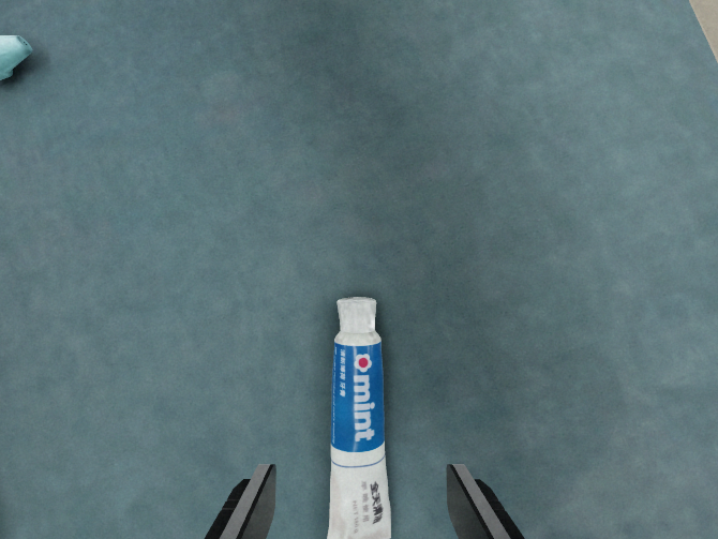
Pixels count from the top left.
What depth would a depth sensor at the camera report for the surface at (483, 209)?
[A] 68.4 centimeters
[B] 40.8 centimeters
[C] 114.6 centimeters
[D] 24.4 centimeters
[D]
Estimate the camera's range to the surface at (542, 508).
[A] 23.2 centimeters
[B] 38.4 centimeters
[A]
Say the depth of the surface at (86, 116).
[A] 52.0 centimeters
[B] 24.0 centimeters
[B]
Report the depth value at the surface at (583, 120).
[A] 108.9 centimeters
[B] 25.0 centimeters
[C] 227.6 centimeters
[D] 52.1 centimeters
[B]
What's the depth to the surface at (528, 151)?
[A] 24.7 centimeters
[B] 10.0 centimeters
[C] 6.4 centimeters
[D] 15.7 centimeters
[A]
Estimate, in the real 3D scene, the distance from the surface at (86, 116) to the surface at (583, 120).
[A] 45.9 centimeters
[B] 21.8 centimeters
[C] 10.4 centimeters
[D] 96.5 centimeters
[A]
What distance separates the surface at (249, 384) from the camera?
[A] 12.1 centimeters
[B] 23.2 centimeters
[B]
